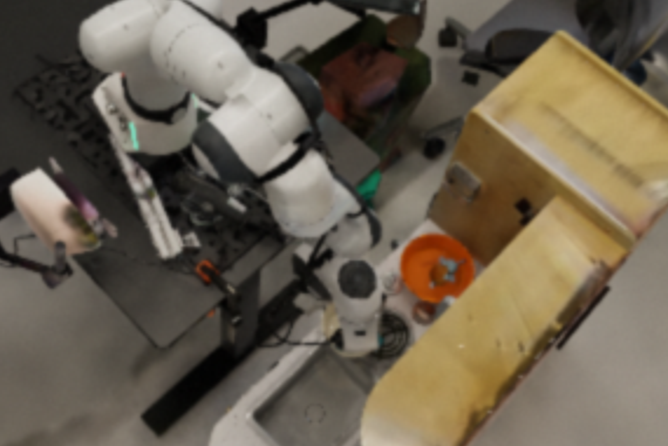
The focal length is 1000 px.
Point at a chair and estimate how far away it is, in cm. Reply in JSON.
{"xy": [500, 43], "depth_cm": 226.1}
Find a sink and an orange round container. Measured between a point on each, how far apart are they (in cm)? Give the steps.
Sink: at (289, 409), depth ~ 207.4 cm
Orange round container: at (413, 278), depth ~ 216.6 cm
Gap in the image plane ~ 36.7 cm
Depth gap = 216.6 - 207.4 = 9.2 cm
Straight-line distance = sqrt(gap in the image plane**2 + depth gap**2) = sqrt(36.7**2 + 9.2**2) = 37.8 cm
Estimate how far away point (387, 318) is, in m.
2.128
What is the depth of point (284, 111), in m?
1.500
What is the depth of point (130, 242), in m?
1.946
